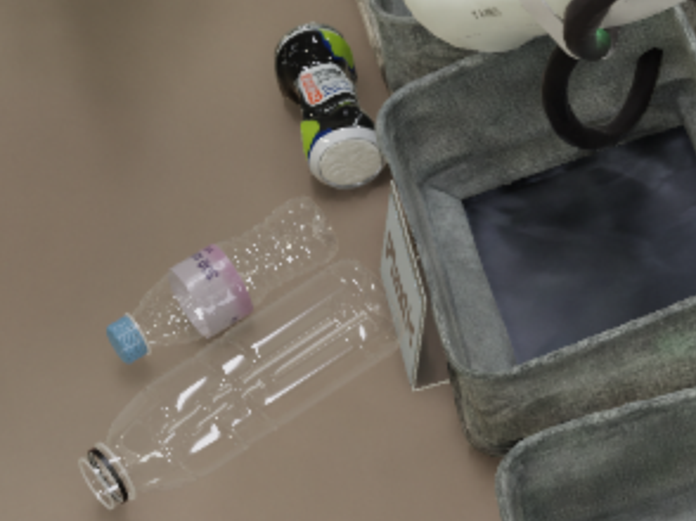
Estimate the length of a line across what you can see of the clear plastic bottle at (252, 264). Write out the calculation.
Physical size ≈ 15.0 cm
Endpoints: (139, 333), (329, 219)
Apparent size = √((329 - 139)² + (333 - 219)²) = 222 px
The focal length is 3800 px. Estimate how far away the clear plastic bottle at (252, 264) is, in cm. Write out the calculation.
Distance from the camera = focal length · physical size / apparent size = 3800 · 15.0 / 222 = 256.8 cm
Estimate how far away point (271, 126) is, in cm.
273.5
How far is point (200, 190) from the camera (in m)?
2.705
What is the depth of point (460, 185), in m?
2.620
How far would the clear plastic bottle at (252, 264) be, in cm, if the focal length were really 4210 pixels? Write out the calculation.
Distance from the camera = focal length · physical size / apparent size = 4210 · 15.0 / 222 = 284.5 cm
